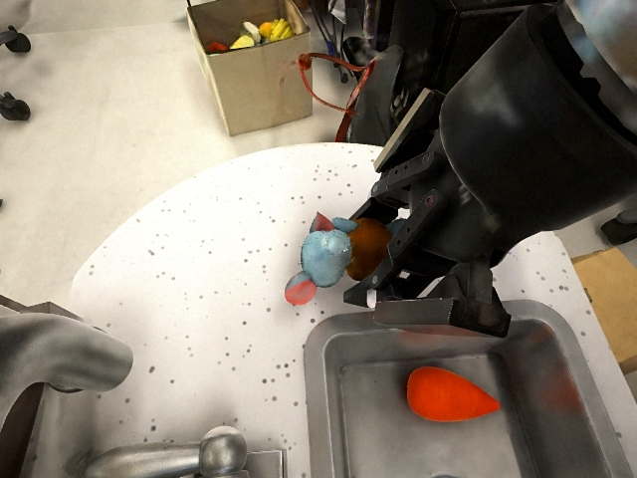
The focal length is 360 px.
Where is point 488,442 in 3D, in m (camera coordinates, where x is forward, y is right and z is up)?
(0.280, 0.130, -0.156)

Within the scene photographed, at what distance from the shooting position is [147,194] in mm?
1028

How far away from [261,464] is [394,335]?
0.120 meters

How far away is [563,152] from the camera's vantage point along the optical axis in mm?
110

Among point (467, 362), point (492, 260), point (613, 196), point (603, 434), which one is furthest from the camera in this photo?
point (467, 362)

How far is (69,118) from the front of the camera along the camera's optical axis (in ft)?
3.894

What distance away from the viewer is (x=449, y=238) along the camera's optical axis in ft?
0.530

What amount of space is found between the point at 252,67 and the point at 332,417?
35.11 inches

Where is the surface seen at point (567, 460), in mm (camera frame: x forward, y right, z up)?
(242, 166, -147)

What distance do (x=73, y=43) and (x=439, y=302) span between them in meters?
1.755

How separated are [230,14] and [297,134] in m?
0.384

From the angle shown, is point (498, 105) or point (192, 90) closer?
point (498, 105)

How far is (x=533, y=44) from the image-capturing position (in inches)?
4.30

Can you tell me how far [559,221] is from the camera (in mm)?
133

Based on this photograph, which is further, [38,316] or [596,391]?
[596,391]

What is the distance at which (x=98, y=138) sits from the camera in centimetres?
113.8

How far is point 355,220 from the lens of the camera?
25.4 centimetres
